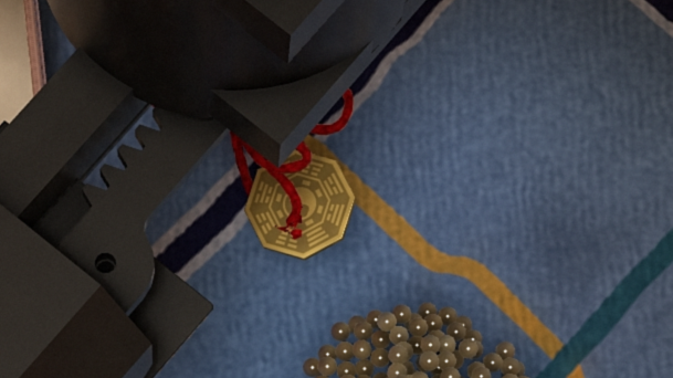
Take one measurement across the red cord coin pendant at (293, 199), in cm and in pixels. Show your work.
Real size ≈ 2.5 cm
Opposite edges: (246, 192), (353, 208)
Apparent size = √((353 - 246)² + (208 - 192)²) = 108 px
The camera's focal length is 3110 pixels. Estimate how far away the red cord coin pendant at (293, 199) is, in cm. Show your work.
Distance = focal length × real size / apparent size = 3110 × 2.5 / 108 = 72.0 cm
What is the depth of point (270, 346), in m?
0.698
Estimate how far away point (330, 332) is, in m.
0.698
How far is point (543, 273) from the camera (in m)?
0.696
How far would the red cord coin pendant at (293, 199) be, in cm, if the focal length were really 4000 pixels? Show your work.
Distance = focal length × real size / apparent size = 4000 × 2.5 / 108 = 92.6 cm
